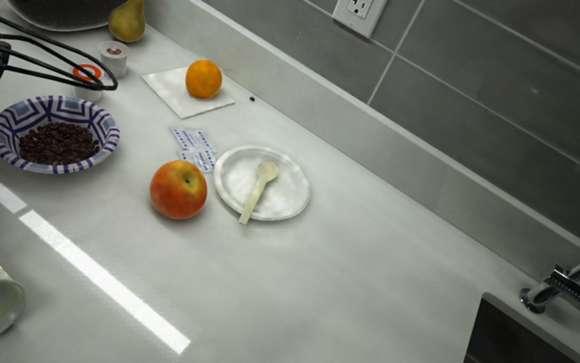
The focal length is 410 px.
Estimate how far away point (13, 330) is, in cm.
41.5
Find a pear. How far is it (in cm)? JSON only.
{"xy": [129, 20], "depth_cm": 74.5}
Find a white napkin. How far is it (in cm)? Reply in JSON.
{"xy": [182, 99], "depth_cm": 72.3}
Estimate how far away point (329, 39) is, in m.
0.676
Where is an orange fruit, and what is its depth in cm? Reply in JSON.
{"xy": [201, 75], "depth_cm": 70.7}
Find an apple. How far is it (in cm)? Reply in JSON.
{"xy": [173, 184], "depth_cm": 52.1}
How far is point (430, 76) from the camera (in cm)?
62.2
